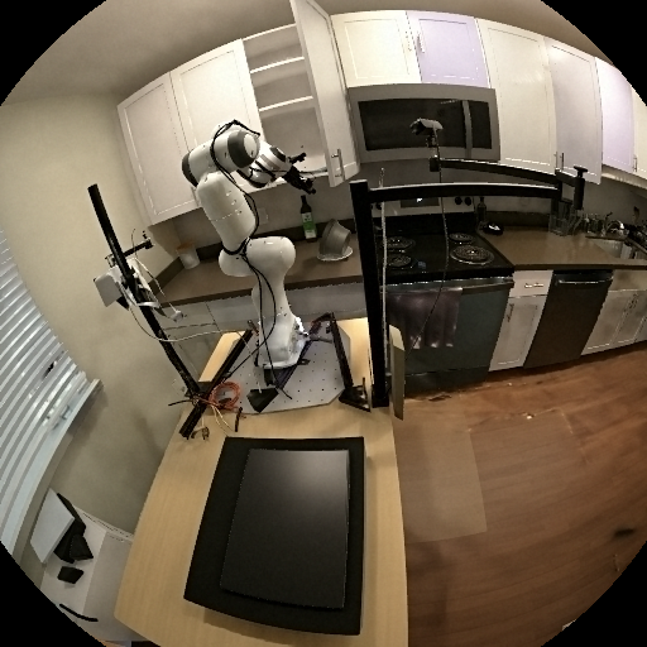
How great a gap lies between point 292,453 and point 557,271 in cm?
161.7

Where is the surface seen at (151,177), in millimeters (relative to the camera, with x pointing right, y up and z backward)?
(-1087, 920, -1272)

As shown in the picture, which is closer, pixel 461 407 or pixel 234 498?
pixel 234 498

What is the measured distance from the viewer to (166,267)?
1734mm

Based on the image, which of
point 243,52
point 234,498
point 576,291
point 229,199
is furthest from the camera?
point 576,291

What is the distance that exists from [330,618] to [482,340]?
1503 mm

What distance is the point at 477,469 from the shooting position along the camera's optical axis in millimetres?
1183

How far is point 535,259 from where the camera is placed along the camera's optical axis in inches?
43.42

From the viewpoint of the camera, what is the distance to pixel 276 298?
2.740 ft

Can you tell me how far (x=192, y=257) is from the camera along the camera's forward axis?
6.013ft

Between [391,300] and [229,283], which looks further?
[229,283]

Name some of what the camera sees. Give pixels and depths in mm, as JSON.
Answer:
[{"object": "dishwasher door", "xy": [566, 290], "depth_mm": 1117}, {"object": "black rectangular slab", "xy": [278, 485], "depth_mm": 488}, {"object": "gray container", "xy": [336, 241], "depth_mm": 1343}, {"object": "cabinet door", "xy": [526, 310], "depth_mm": 1257}]

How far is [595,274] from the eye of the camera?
3.325ft

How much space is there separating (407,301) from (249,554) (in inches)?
44.18

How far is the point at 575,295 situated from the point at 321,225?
174.1 centimetres

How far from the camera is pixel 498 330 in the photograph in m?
1.323

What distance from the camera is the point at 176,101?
3.227ft

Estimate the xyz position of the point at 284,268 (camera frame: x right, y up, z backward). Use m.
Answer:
(-0.111, 0.159, -0.760)
